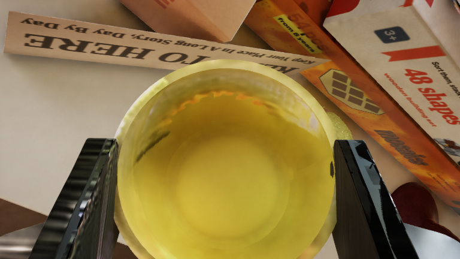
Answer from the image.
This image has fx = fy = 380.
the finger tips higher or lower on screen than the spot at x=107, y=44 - Lower.
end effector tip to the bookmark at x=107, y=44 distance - 0.09 m.
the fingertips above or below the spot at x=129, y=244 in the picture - Above.
